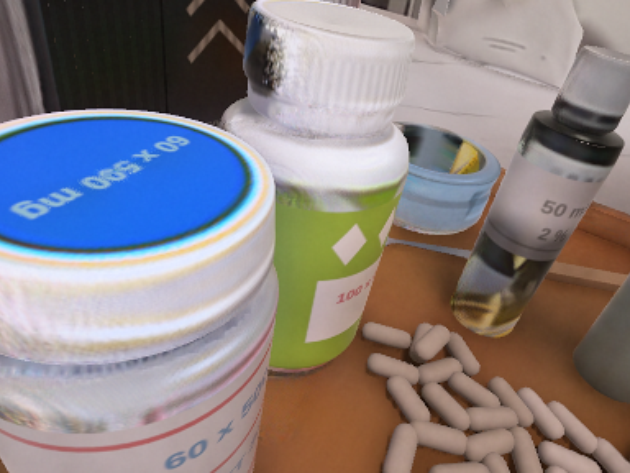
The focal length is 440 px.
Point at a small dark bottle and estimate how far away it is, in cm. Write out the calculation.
Location: (553, 148)
Edges: (490, 205), (565, 242)
Size in pixels = √((565 - 490)² + (242 - 205)²) = 84 px
True size ≈ 2.8 cm
Distance from the camera = focal length · true size / size in pixels = 440 · 2.8 / 84 = 14.7 cm
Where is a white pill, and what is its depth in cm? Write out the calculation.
Location: (399, 386)
Edges: (392, 376), (421, 420)
Size in pixels = √((421 - 392)² + (420 - 376)²) = 53 px
True size ≈ 1.7 cm
Distance from the camera = focal length · true size / size in pixels = 440 · 1.7 / 53 = 14.1 cm
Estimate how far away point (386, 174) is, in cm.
10.8
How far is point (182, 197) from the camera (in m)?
0.06
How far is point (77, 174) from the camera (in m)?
0.06
